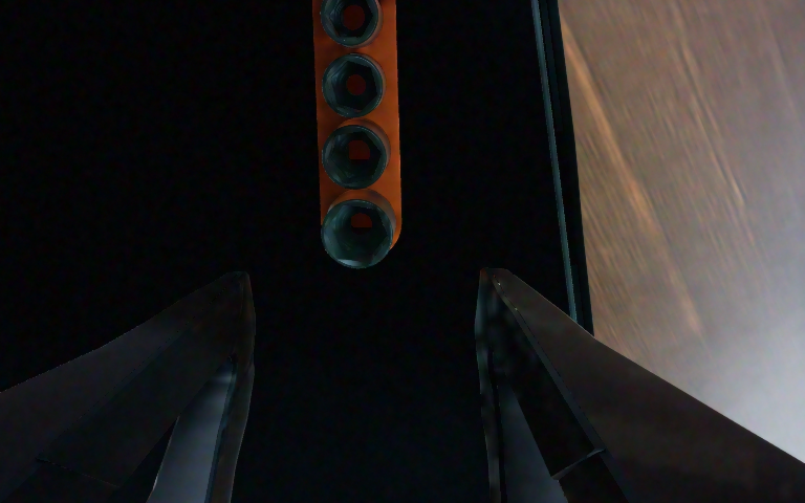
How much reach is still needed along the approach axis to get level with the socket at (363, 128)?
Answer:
30 mm.
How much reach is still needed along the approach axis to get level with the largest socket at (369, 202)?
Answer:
25 mm.
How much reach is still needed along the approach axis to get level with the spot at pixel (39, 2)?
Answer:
64 mm.
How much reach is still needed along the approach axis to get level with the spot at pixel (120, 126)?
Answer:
56 mm.
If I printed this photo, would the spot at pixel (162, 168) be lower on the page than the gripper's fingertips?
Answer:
No.
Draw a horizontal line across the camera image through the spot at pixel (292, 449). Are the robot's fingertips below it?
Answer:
No.
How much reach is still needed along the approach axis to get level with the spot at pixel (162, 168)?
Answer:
54 mm.
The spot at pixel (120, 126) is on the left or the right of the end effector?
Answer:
Left.
